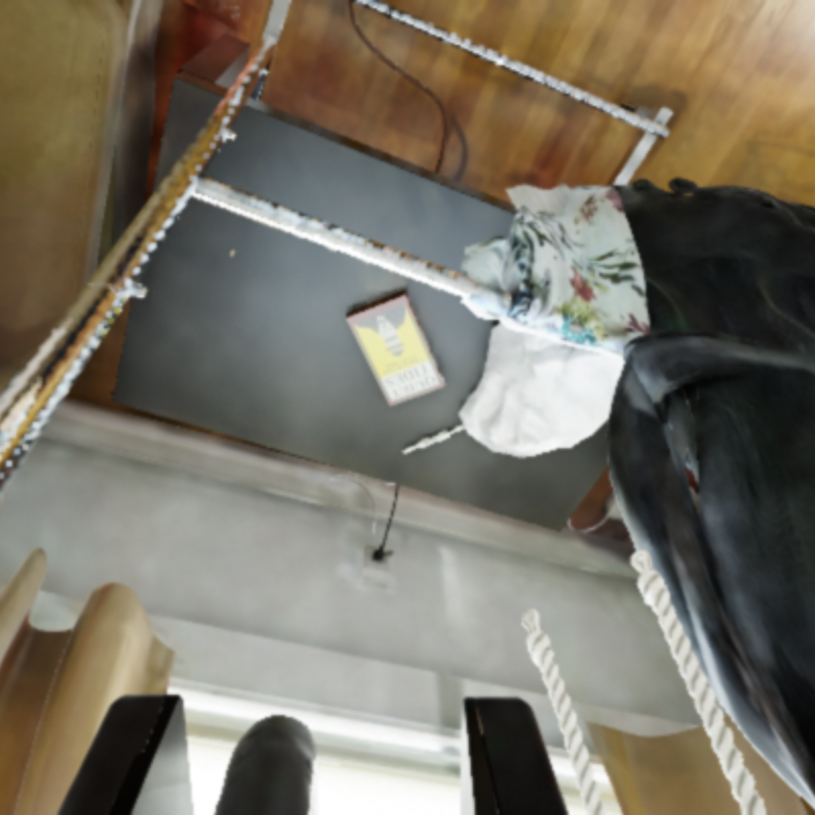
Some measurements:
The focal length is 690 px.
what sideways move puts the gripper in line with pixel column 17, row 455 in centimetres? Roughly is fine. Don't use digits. left fourteen centimetres
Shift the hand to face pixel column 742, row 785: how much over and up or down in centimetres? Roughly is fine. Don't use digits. right eighteen centimetres and down twenty centimetres
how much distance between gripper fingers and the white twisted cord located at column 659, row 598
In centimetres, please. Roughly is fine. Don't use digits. thirty-eight centimetres
